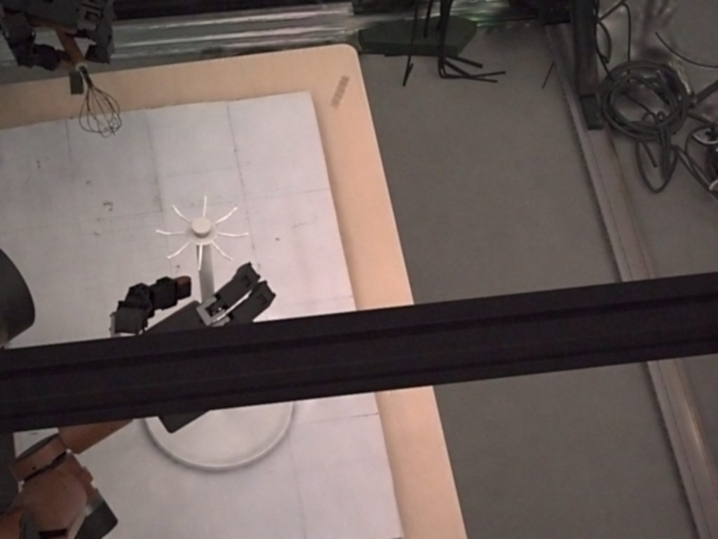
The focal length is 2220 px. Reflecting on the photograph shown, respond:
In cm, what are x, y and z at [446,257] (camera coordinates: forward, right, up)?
(401.9, 16.0, 2.1)

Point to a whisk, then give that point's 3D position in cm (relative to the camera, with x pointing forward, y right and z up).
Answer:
(78,66), at (331.6, -41.9, 30.4)

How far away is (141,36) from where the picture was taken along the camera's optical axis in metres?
4.27

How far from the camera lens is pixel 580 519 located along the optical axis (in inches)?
146.47

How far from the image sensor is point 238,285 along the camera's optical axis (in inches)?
108.94

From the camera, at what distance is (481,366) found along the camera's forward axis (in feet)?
4.70

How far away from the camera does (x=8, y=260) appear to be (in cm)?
242.3

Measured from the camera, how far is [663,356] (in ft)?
4.76

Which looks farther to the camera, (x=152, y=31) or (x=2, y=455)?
(x=152, y=31)

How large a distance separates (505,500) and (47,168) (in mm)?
985

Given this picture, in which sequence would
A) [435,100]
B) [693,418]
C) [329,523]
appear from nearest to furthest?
[329,523], [693,418], [435,100]

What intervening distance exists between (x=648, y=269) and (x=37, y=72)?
122.6cm

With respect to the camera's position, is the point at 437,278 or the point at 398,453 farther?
the point at 437,278

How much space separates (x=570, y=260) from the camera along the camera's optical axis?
13.191ft

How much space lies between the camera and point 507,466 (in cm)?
377.6

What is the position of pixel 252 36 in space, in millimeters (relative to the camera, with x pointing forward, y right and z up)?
(4276, -206, 448)

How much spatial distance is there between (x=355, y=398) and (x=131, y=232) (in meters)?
0.43

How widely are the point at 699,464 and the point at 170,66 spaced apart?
1.12 m
